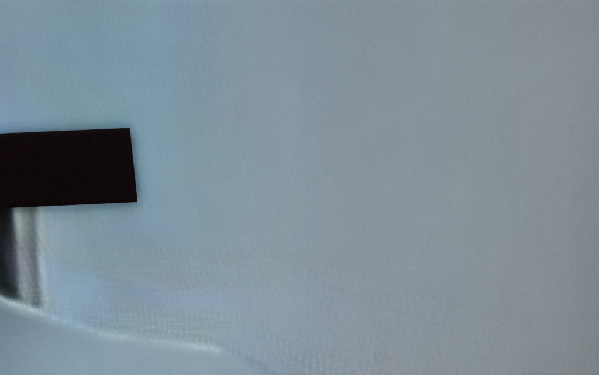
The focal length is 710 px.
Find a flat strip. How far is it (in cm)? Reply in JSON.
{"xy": [82, 179], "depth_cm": 22.3}
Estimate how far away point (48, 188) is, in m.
0.224
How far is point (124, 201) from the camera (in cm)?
22.6
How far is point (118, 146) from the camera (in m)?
0.221
